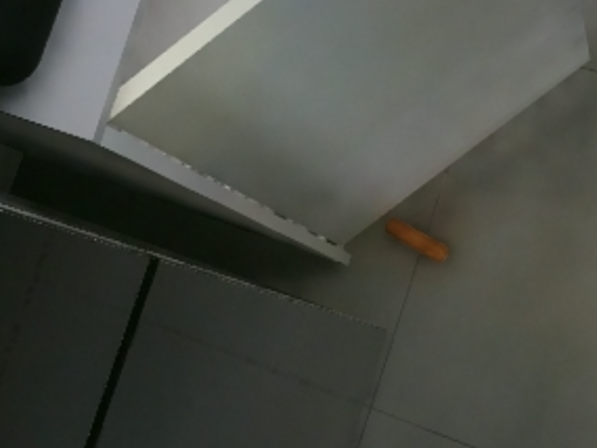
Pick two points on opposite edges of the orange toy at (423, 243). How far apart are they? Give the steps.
Actual size ≈ 10.1 cm
Edges: (387, 223), (446, 256)
Size in the image = √((446 − 387)² + (256 − 223)²) = 68 px
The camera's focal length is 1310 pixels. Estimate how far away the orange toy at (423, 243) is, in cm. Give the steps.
Depth = focal length × actual size / size in the image = 1310 × 10.1 / 68 = 194.6 cm
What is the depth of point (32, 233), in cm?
83.0
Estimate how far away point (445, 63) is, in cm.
156.2
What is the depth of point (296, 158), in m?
1.530
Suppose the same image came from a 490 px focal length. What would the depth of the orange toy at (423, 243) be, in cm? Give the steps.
Depth = focal length × actual size / size in the image = 490 × 10.1 / 68 = 72.8 cm
